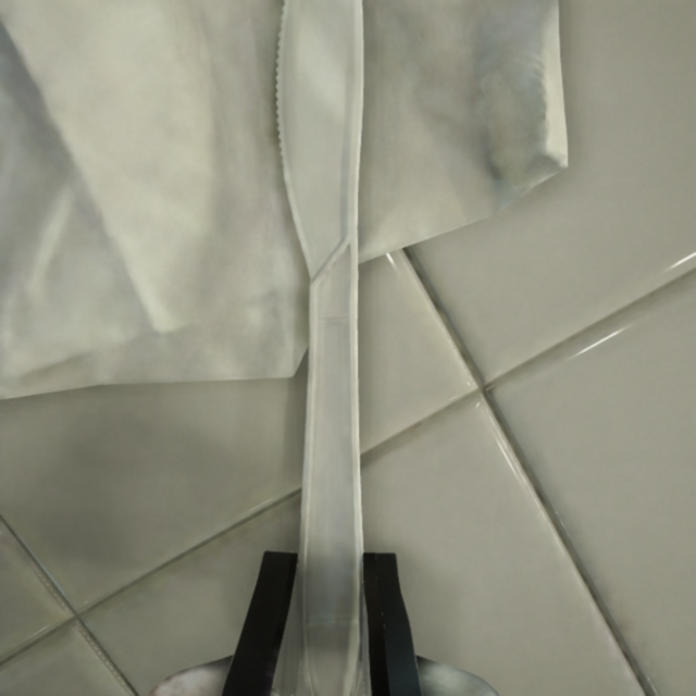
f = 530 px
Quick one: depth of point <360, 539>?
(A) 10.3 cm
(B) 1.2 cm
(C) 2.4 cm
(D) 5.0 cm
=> A
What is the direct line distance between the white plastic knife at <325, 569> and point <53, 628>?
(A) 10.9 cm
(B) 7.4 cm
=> B
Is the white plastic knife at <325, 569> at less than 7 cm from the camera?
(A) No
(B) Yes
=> A
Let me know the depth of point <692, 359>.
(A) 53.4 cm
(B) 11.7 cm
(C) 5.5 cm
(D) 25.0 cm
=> B
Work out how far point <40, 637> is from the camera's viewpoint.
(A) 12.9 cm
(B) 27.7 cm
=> A
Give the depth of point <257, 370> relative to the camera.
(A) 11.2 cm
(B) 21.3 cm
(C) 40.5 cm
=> A
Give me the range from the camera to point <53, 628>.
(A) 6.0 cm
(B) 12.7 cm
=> B
